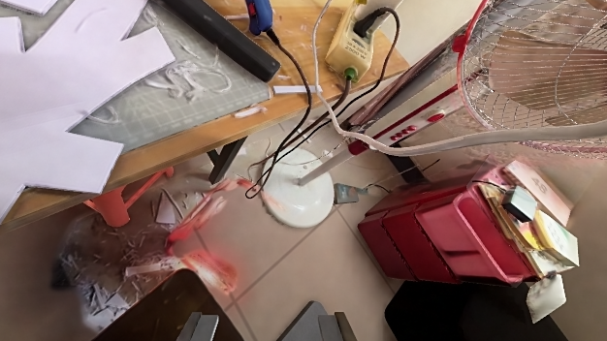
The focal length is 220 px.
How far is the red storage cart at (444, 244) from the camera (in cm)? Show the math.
True span ≈ 48.1 cm
Edges: (422, 178), (458, 283)
Span in pixels = √((458 - 422)² + (283 - 178)²) = 111 px
Distance = focal length × true span / span in pixels = 220 × 48.1 / 111 = 95.3 cm
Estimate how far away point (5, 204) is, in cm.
11.0
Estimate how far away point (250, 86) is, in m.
0.219
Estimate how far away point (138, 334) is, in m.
0.324
